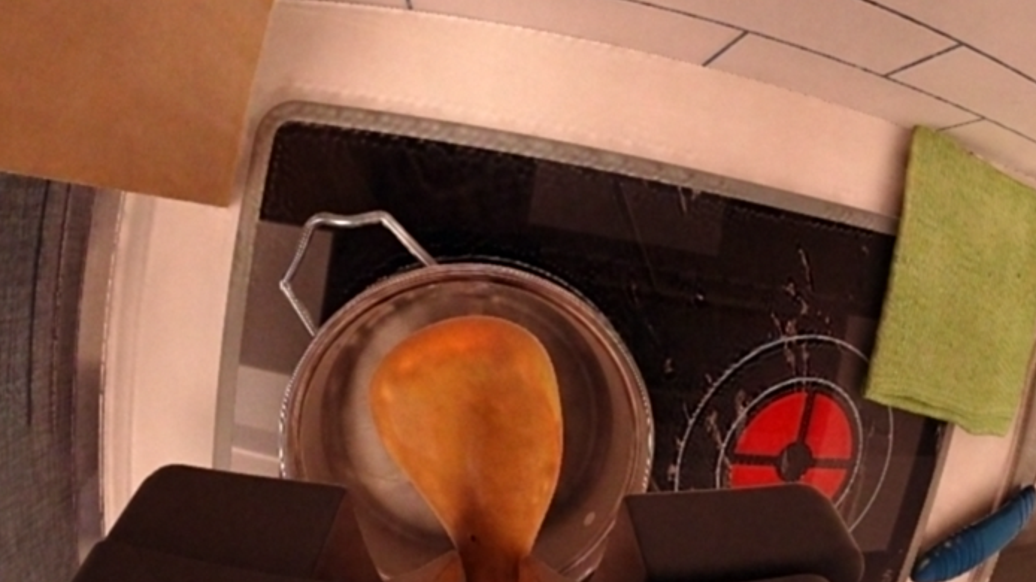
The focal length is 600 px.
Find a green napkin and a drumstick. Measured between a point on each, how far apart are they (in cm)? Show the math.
Green napkin: pixel (996, 229), depth ≈ 18.2 cm
Drumstick: pixel (466, 409), depth ≈ 13.0 cm
Offset in the image plane ≈ 21.2 cm
Depth offset = 18.2 − 13.0 = 5.2 cm
Total distance = √(offset in the image plane² + depth offset²) = √(21.2² + 5.2²) = 21.8 cm
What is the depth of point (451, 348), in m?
0.14
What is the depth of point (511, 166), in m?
0.18
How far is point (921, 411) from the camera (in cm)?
18.4
